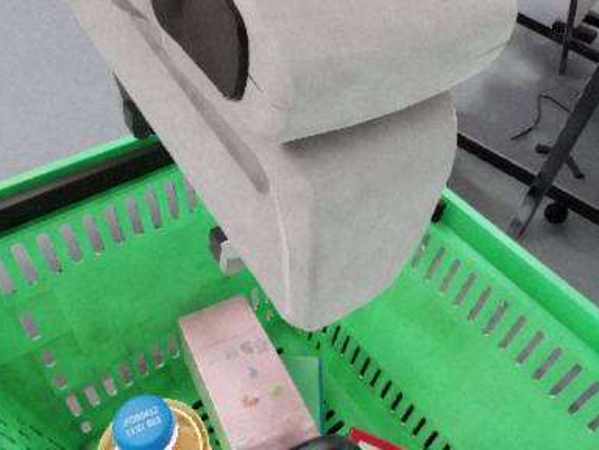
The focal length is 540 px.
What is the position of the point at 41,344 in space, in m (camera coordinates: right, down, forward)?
(-0.156, 0.073, 0.335)

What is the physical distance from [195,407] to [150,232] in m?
0.17

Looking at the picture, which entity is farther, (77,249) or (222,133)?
(77,249)

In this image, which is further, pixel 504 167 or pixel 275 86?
pixel 504 167

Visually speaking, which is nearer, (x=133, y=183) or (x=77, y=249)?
(x=133, y=183)

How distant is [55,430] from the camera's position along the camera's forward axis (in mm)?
378

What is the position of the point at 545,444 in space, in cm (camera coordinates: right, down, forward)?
(14.0, 12.5, 29.7)

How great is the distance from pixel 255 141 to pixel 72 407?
3.850 ft

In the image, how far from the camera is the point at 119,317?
1.193ft

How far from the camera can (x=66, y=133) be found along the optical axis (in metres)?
1.69

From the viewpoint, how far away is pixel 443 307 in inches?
12.80

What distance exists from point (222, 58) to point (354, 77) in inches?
0.96

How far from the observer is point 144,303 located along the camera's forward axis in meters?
0.37

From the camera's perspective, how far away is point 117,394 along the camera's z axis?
40.4 centimetres

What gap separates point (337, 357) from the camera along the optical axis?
1.437 feet

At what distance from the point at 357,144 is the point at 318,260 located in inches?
1.08

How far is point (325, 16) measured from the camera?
0.291 ft
